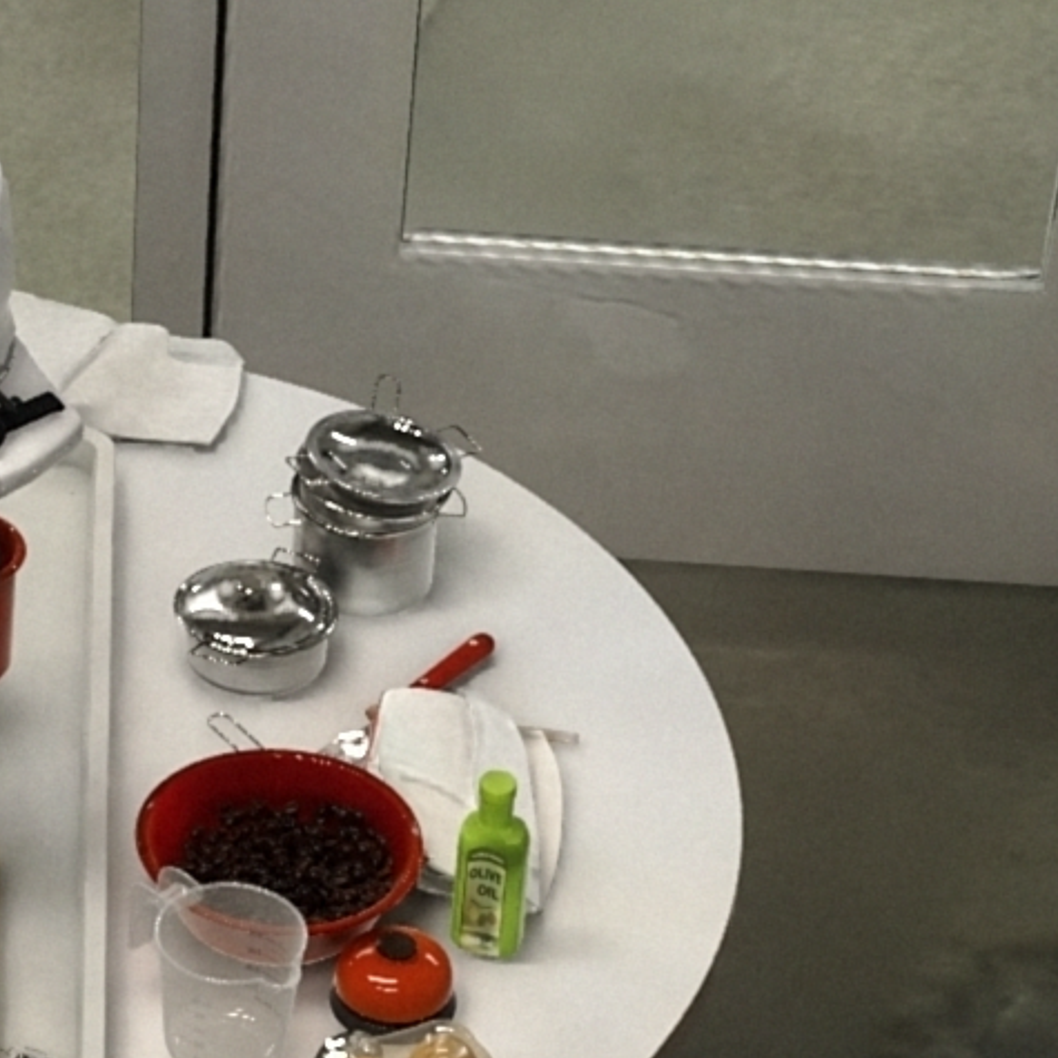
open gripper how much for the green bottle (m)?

Around 0.04m.

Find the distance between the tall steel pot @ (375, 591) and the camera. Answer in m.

Around 2.64m.

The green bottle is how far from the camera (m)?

Around 2.37m.

